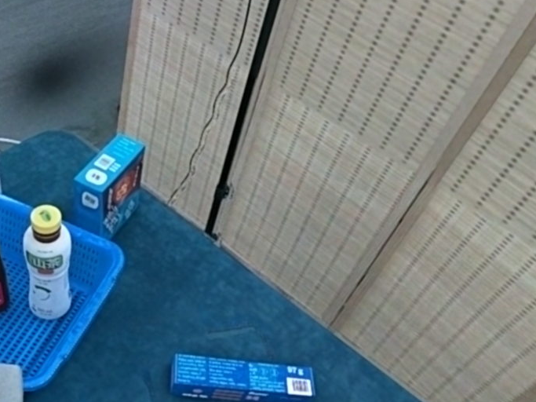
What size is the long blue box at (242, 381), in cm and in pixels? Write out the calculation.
True span ≈ 21.8 cm
Endpoints: (171, 374), (313, 389)
Span in the image = √((313 - 171)² + (389 - 374)²) = 143 px
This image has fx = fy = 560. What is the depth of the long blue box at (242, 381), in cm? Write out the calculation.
Distance from the camera = focal length × true span / span in the image = 560 × 21.8 / 143 = 85.4 cm
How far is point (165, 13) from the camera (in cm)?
157.5
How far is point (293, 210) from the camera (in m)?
1.623
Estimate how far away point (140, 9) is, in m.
1.638
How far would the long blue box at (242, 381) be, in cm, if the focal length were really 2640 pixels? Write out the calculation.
Distance from the camera = focal length × true span / span in the image = 2640 × 21.8 / 143 = 402.5 cm
